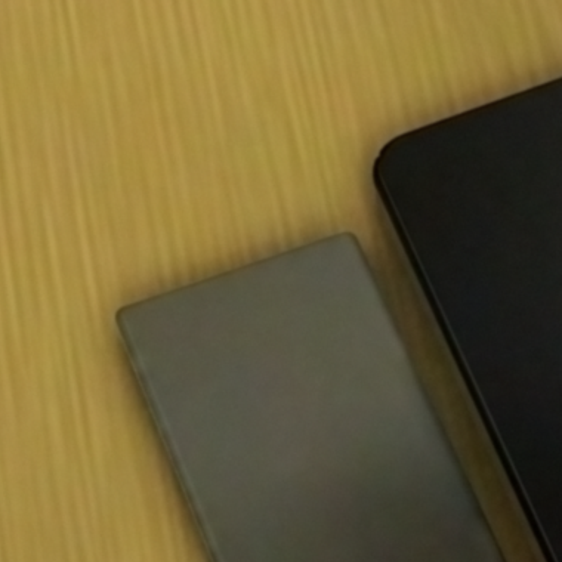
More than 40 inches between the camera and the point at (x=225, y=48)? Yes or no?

No.

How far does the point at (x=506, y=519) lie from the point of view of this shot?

Approximately 15.8 inches.

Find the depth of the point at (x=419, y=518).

Approximately 15.5 inches.

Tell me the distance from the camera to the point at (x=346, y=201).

Approximately 17.0 inches.

